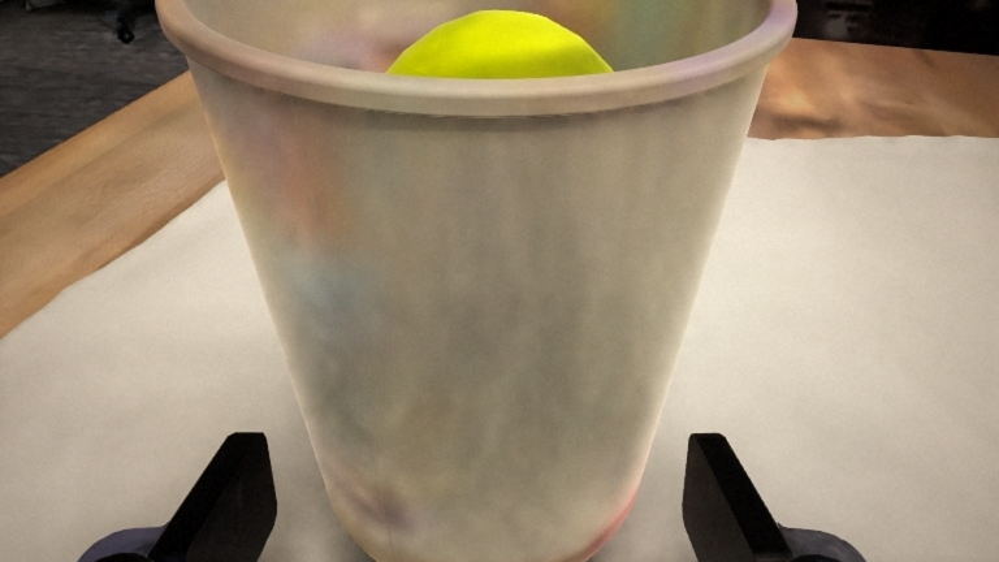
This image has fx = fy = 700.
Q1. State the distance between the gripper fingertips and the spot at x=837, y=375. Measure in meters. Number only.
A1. 0.116

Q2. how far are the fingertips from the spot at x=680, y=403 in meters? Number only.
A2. 0.070

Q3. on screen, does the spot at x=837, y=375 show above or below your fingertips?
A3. above

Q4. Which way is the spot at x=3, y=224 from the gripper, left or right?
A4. left

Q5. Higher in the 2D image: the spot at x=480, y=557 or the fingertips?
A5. the fingertips

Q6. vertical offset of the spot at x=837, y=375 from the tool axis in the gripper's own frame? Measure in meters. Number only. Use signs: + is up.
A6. -0.010

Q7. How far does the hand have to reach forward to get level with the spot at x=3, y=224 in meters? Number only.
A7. 0.146

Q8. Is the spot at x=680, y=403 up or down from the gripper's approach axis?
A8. down

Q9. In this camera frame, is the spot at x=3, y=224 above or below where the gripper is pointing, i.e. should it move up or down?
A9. up

